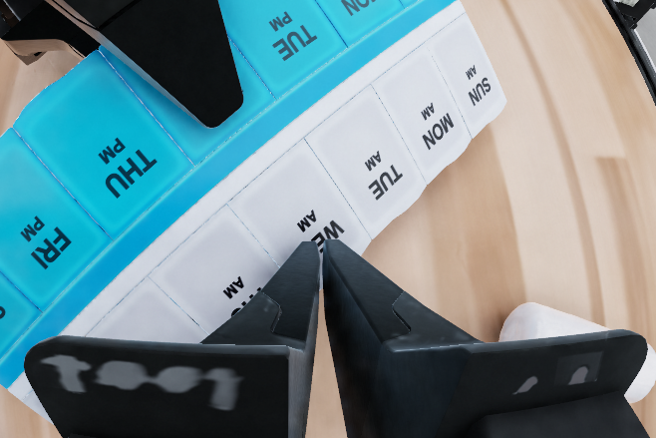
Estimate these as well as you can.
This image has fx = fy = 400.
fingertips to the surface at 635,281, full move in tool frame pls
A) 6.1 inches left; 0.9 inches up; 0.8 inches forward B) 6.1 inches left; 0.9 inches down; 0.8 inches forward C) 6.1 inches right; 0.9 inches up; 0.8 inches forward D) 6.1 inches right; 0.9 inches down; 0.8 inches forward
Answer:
D)
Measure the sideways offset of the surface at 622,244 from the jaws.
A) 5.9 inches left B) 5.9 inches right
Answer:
B)
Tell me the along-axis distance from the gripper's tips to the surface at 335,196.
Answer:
0.3 inches
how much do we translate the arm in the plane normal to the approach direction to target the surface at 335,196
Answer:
0.2 inches right; 0.6 inches up
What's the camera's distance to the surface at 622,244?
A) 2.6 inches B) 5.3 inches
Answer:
B)
